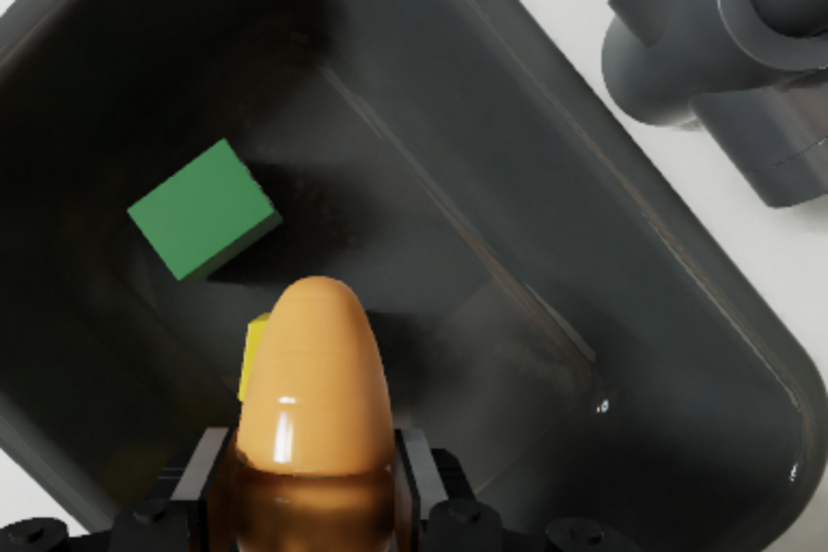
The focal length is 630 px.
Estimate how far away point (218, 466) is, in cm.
12.7
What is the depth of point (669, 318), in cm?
18.7
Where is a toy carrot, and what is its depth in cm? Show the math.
Position in the image: (333, 428)
Opposite edges: (314, 276), (314, 475)
Span in pixels = 475 - 276 = 199 px
Physical span ≈ 4.3 cm
Depth = focal length * physical span / span in pixels = 630 * 4.3 / 199 = 13.6 cm
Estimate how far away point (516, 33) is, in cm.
15.6
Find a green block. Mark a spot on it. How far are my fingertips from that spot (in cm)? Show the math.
Where the fingertips would meet: pixel (314, 476), depth ≈ 14.7 cm
Green block: pixel (218, 199), depth ≈ 18.9 cm
Ahead = object depth - fingertip depth = 18.9 - 14.7 = 4.2 cm
Right of the fingertips ≈ -3.0 cm
Down from the fingertips ≈ -7.6 cm
Straight-line distance = sqrt(ahead^2 + right^2 + down^2) = sqrt(4.2^2 + (-3.0)^2 + (-7.6)^2) = 9.2 cm
